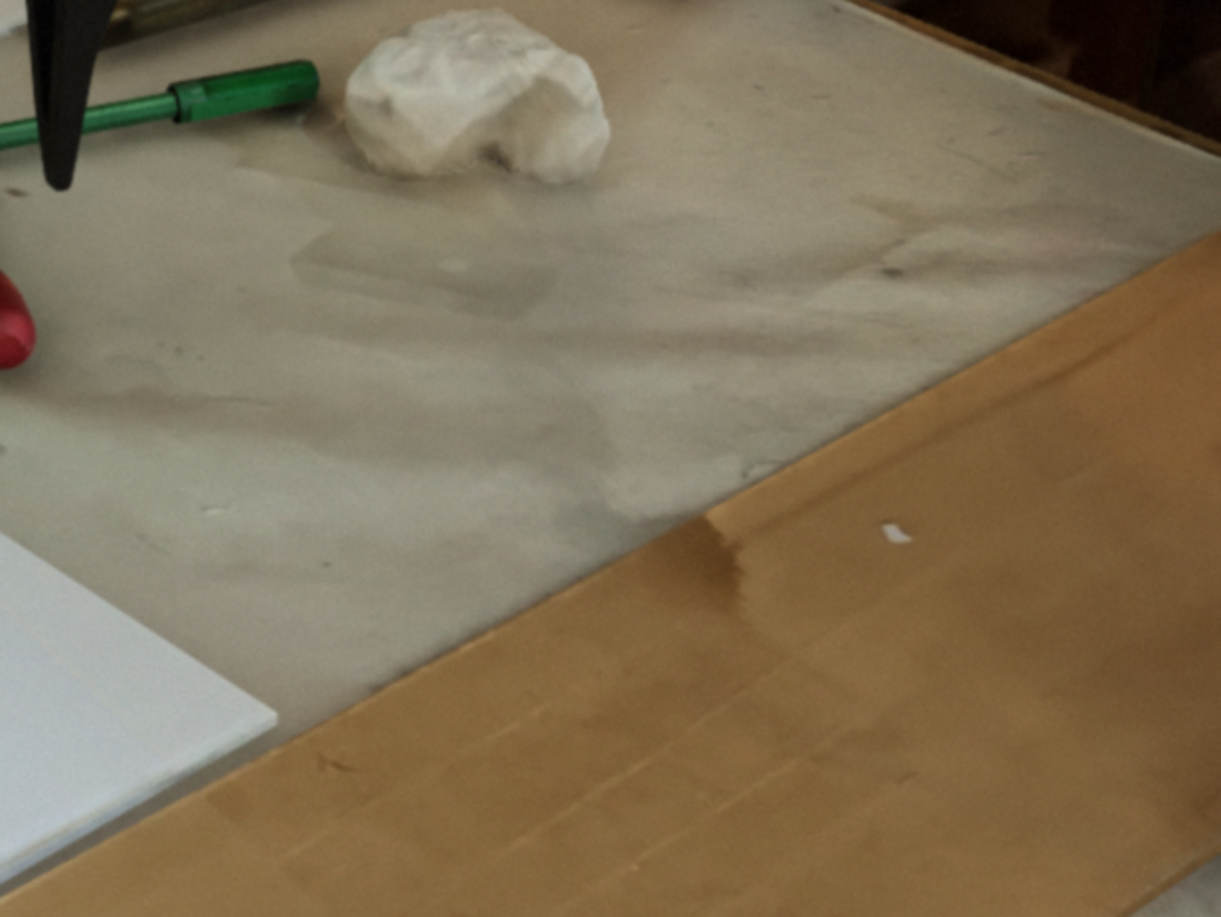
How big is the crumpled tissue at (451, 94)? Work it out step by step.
Real span ≈ 5.9 cm
Edges: (346, 91), (600, 99)
Apparent span = sqrt((600 - 346)^2 + (99 - 91)^2) = 254 px
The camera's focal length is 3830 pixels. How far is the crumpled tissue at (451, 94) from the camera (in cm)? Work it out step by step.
Depth = focal length * real span / apparent span = 3830 * 5.9 / 254 = 89.0 cm
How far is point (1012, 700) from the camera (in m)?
0.72
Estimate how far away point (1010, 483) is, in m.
0.79
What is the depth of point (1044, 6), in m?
2.50
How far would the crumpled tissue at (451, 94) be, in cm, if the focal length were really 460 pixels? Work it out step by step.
Depth = focal length * real span / apparent span = 460 * 5.9 / 254 = 10.7 cm
